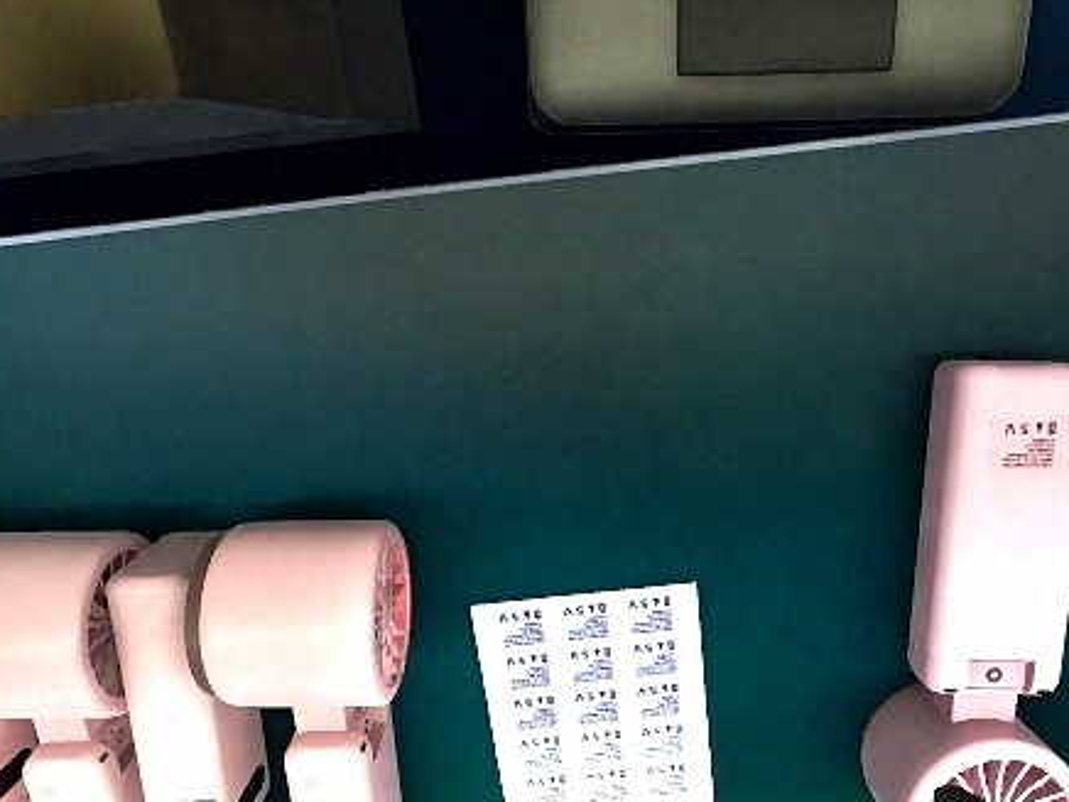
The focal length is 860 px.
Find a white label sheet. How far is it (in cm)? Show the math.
Location: (572, 727)
Endpoints: (493, 726), (705, 705)
Size in the image = sqrt((705 - 493)^2 + (726 - 705)^2) = 213 px
Physical size ≈ 8.3 cm
Distance = focal length * physical size / size in the image = 860 * 8.3 / 213 = 33.5 cm
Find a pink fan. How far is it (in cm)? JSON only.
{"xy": [310, 633], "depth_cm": 25.4}
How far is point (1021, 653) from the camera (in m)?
0.28
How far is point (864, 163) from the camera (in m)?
0.27
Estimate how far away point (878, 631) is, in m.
0.33
